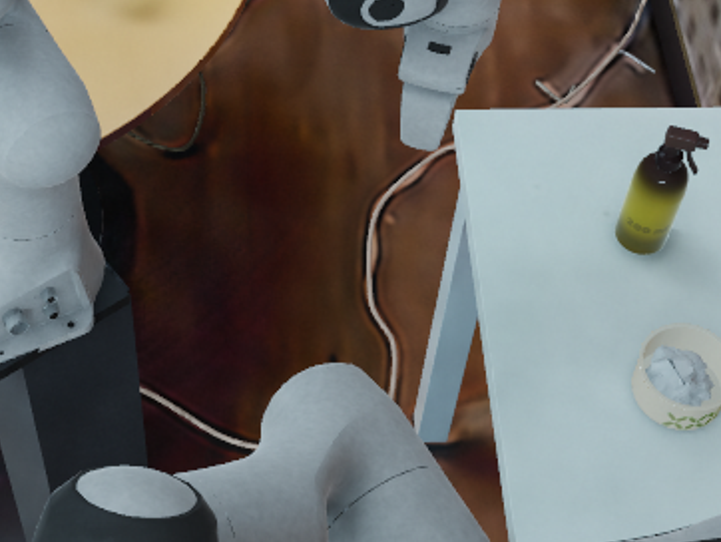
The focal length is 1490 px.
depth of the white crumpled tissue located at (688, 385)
approx. 1.55 m
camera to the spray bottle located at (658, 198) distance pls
approx. 1.62 m
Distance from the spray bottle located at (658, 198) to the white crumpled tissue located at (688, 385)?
approx. 0.21 m
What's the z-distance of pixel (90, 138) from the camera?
approx. 1.31 m
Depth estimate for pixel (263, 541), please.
approx. 0.98 m
